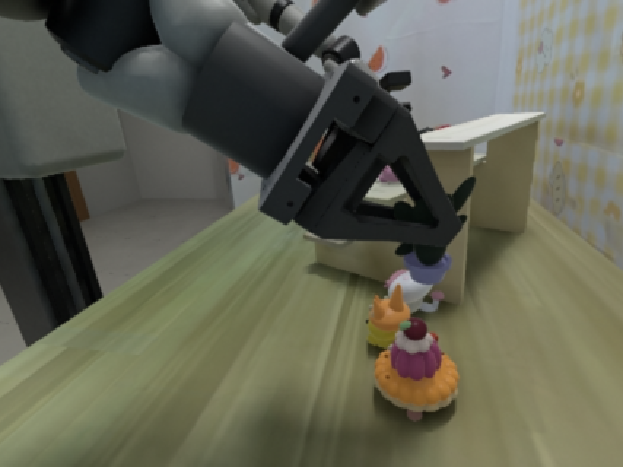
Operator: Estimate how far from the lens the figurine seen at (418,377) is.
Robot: 233 millimeters.
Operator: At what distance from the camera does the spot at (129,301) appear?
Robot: 425 millimeters.
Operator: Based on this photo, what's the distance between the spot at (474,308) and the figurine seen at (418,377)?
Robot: 153 millimeters.
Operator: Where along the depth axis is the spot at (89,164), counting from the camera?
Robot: 515 millimeters.
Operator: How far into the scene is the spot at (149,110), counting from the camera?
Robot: 157 millimeters.
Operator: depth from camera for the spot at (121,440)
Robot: 240 millimeters.
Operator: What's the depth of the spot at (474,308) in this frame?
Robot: 354 millimeters.
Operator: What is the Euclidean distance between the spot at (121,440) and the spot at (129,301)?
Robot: 214 millimeters.
